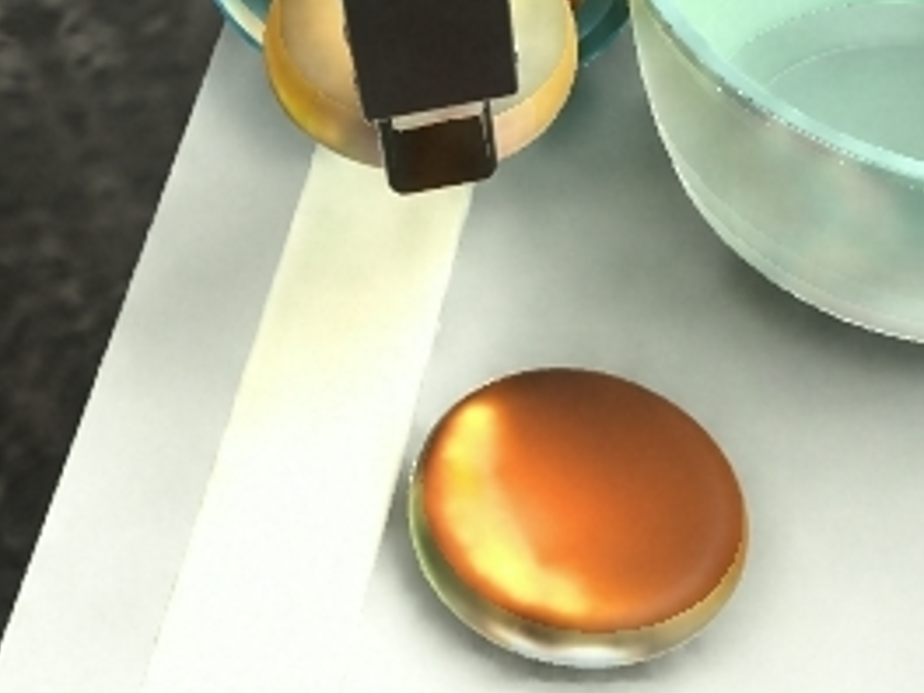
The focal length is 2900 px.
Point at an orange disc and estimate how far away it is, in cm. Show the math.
Location: (645, 561)
Endpoints: (409, 518), (749, 518)
Size in the image = 749 - 409 = 340 px
True size ≈ 6.5 cm
Depth = focal length · true size / size in the image = 2900 · 6.5 / 340 = 55.4 cm
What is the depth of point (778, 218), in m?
0.567
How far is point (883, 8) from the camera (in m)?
0.668
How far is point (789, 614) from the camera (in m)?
0.554
